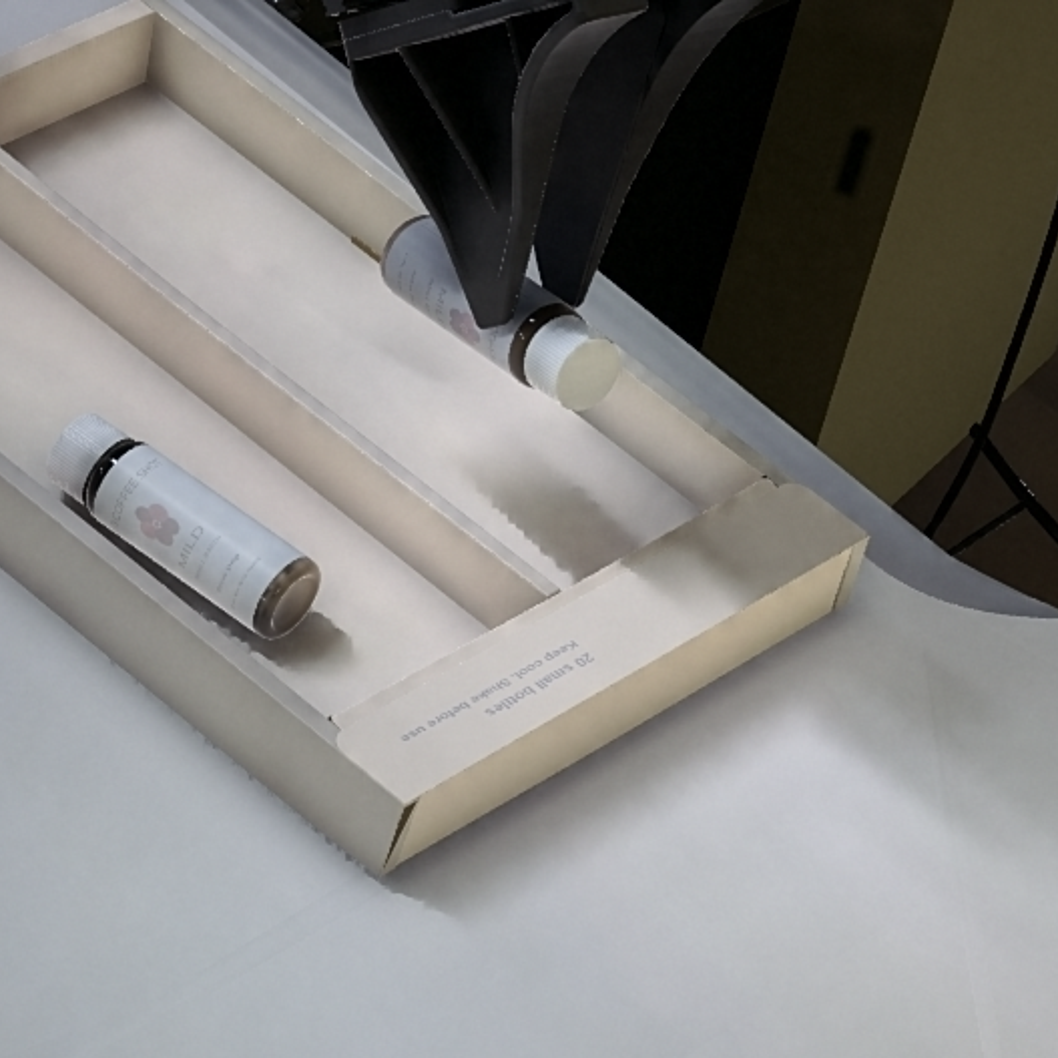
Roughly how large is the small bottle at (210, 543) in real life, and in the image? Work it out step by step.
True size ≈ 6.6 cm
Endpoints: (98, 464), (306, 612)
Size in pixels = √((306 − 98)² + (612 − 464)²) = 255 px
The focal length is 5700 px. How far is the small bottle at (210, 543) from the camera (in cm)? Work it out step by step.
Depth = focal length × true size ÷ size in pixels = 5700 × 6.6 ÷ 255 = 147.5 cm
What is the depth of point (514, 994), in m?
1.405
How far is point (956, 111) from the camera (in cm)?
249.8
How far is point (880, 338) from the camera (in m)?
2.575
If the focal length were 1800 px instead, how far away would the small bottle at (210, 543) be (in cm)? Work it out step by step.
Depth = focal length × true size ÷ size in pixels = 1800 × 6.6 ÷ 255 = 46.6 cm
